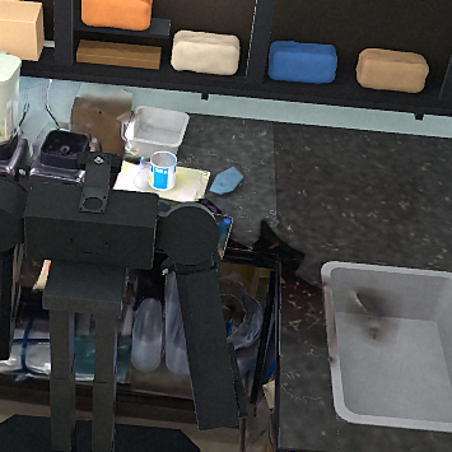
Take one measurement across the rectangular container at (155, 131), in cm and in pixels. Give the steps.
Actual size: about 16.4 cm
Edge pixels: (127, 128), (183, 138)
Apparent size = sqrt((183 - 127)^2 + (138 - 128)^2) = 57 px
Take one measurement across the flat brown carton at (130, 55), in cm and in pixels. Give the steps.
Actual size: about 23.9 cm
Edge pixels: (77, 50), (160, 58)
Apparent size = sqrt((160 - 77)^2 + (58 - 50)^2) = 83 px
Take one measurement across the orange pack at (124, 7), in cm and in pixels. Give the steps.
Actual size: about 19.3 cm
Edge pixels: (81, 3), (151, 10)
Apparent size = sqrt((151 - 81)^2 + (10 - 3)^2) = 70 px
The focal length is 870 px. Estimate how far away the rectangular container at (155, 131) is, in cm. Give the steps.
Depth = focal length * actual size / apparent size = 870 * 16.4 / 57 = 250.3 cm
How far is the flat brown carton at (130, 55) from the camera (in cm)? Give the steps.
Depth = focal length * actual size / apparent size = 870 * 23.9 / 83 = 250.5 cm
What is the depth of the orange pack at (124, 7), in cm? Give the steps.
Depth = focal length * actual size / apparent size = 870 * 19.3 / 70 = 239.9 cm
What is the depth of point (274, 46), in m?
2.489
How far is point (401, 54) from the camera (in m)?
2.498
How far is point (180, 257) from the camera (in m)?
1.759
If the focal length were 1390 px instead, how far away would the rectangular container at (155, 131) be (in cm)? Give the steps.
Depth = focal length * actual size / apparent size = 1390 * 16.4 / 57 = 399.9 cm
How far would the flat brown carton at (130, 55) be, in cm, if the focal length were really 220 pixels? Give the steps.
Depth = focal length * actual size / apparent size = 220 * 23.9 / 83 = 63.3 cm
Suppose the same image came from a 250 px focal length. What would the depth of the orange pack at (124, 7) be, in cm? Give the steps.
Depth = focal length * actual size / apparent size = 250 * 19.3 / 70 = 68.9 cm
